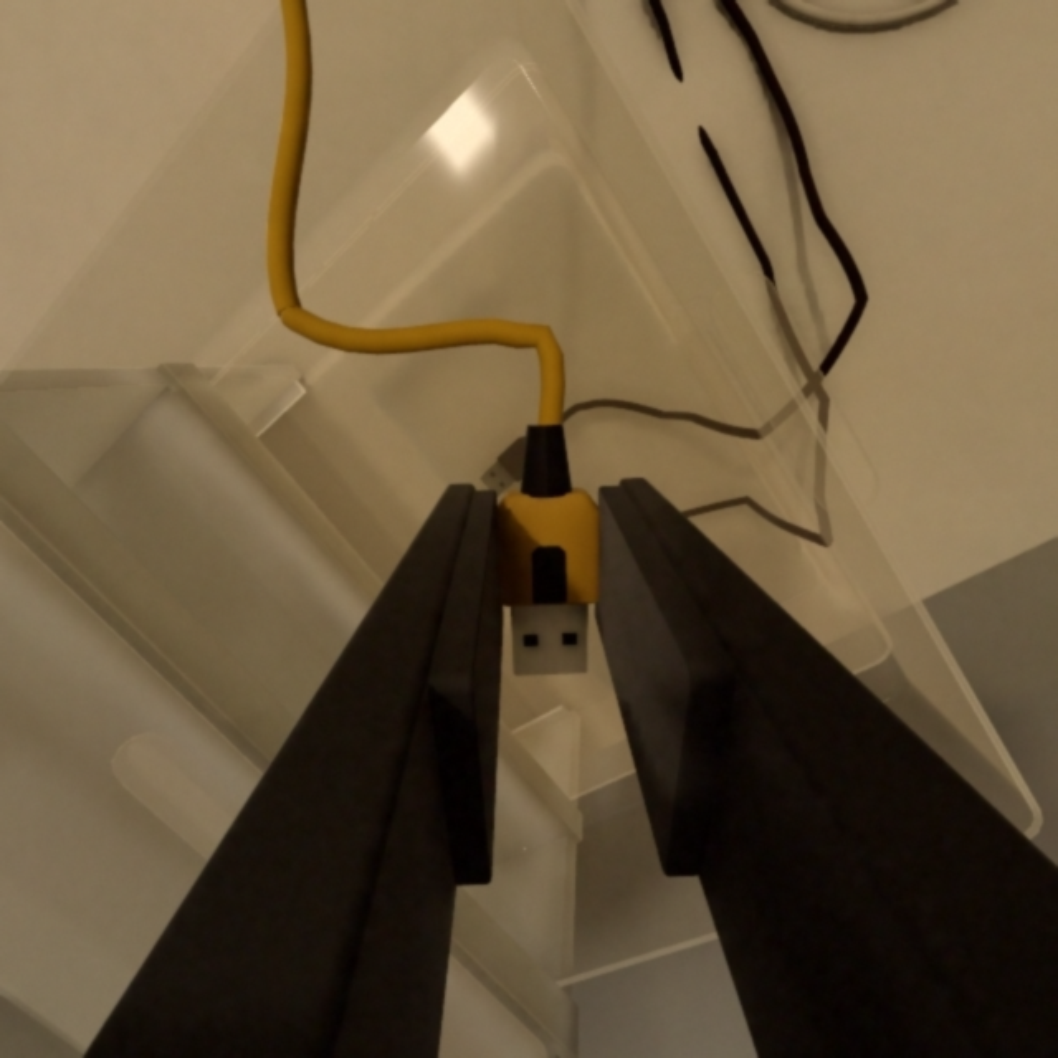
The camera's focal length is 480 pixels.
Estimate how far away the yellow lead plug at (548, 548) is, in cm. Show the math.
Physical size ≈ 3.9 cm
Edge pixels: (548, 425), (548, 674)
Apparent size = 674 - 425 = 249 px
Distance from the camera = focal length * physical size / apparent size = 480 * 3.9 / 249 = 7.5 cm
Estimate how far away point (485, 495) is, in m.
0.066
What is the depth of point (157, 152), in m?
0.196
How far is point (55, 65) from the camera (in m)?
0.190
